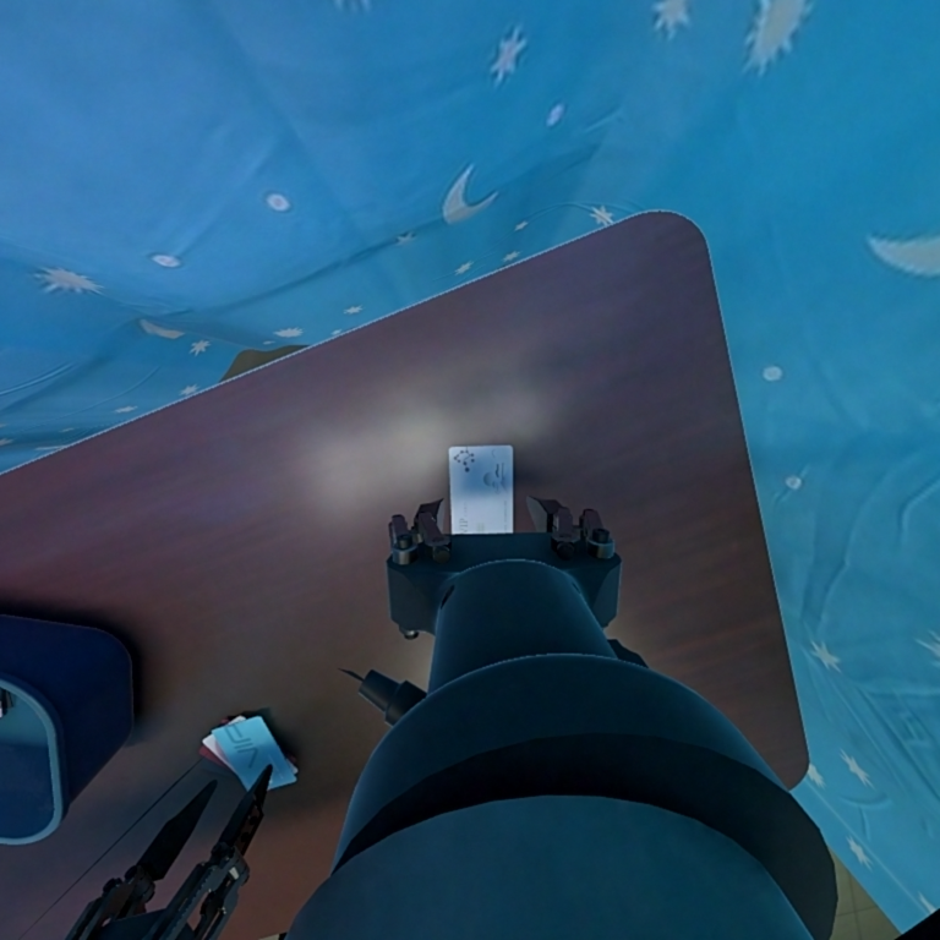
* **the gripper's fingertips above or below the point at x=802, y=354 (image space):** below
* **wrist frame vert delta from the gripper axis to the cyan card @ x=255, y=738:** down by 0.25m
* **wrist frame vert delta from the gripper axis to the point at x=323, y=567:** down by 0.07m
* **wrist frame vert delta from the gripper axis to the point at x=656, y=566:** down by 0.07m
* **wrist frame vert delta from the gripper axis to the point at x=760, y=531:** down by 0.04m
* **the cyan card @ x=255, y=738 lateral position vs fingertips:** left by 0.23m
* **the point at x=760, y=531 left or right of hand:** right
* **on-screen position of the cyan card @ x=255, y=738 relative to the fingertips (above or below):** below
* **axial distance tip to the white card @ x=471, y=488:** 0.03m
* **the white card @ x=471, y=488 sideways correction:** left by 0.01m
